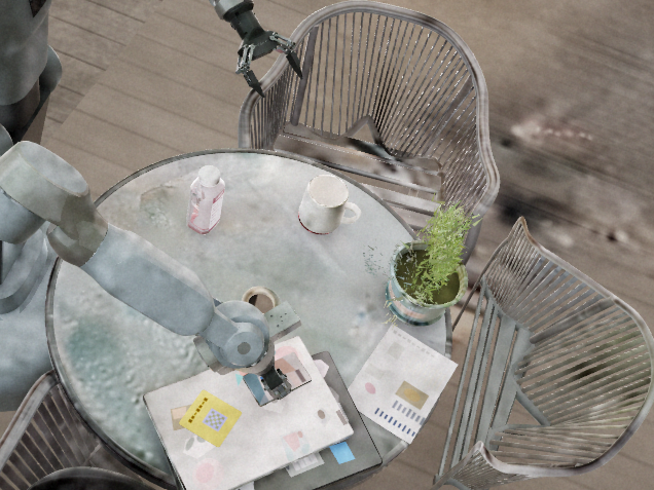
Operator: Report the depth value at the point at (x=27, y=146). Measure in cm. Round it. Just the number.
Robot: 108
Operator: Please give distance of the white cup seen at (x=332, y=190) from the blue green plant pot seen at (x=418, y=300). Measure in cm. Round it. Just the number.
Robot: 35
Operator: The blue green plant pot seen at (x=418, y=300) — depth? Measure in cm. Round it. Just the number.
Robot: 165
